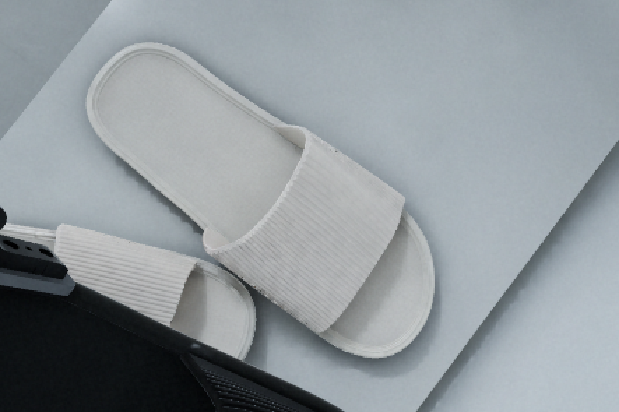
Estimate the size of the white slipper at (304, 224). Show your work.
Actual size ≈ 25.2 cm
Endpoints: (98, 73), (428, 315)
Size in the image = √((428 − 98)² + (315 − 73)²) = 409 px
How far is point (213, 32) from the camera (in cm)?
39.6
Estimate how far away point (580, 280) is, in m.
0.331
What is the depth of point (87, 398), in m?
0.270
